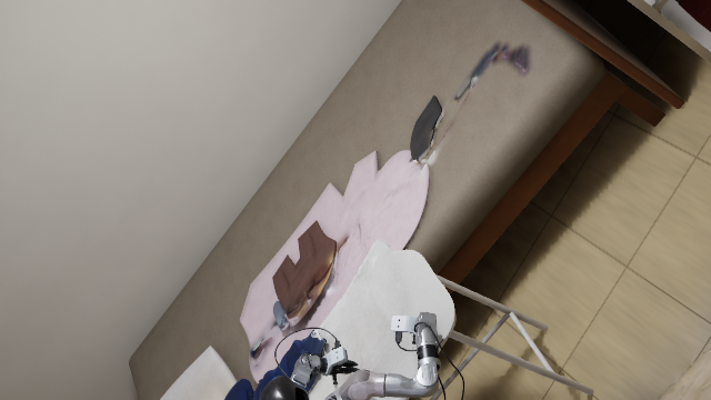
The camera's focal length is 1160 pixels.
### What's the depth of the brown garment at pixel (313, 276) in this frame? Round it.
~4.4 m

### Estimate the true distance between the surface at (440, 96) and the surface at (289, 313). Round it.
~1.0 m

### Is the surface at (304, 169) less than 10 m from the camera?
Yep

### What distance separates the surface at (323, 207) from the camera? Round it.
~4.6 m

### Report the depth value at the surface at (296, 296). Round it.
~4.5 m

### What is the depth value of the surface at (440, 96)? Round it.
~4.4 m

